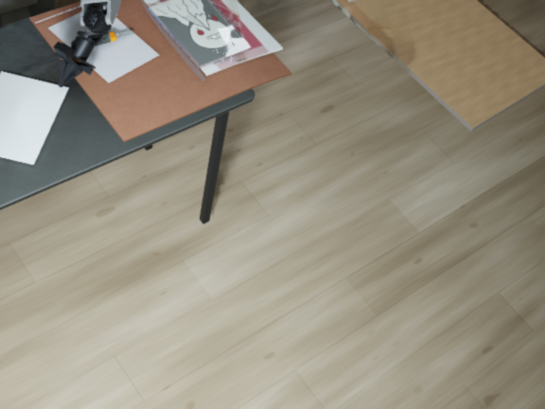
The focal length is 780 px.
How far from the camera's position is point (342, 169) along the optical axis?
3258 millimetres

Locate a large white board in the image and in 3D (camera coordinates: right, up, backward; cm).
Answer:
[3, 113], at (-76.3, 25.9, -223.6)

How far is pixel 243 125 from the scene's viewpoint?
10.851 ft

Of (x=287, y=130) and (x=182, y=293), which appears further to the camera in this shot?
(x=287, y=130)

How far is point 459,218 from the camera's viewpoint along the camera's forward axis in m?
3.214

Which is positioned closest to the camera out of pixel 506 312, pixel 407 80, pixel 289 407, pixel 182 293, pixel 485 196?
pixel 289 407

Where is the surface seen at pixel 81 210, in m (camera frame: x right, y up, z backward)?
(-0.711, -0.023, -2.933)

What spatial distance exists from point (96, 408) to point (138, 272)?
0.519 meters

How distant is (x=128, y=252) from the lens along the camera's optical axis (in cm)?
286.3

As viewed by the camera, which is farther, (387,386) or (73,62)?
(387,386)

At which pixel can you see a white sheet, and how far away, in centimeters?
(110, 69), 239.9 centimeters

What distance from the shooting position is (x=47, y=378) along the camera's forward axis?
2547 millimetres

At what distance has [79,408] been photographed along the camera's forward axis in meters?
2.507

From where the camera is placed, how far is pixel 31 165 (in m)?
2.160

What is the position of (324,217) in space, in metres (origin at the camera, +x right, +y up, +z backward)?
(0.206, -0.051, -3.101)

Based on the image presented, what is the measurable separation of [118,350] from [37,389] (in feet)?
0.926

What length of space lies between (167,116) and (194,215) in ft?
2.417

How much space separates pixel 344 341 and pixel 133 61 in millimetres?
1221

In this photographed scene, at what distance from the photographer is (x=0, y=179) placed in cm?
211.7

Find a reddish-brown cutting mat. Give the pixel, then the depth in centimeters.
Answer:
(167, 100), 236.9 centimeters
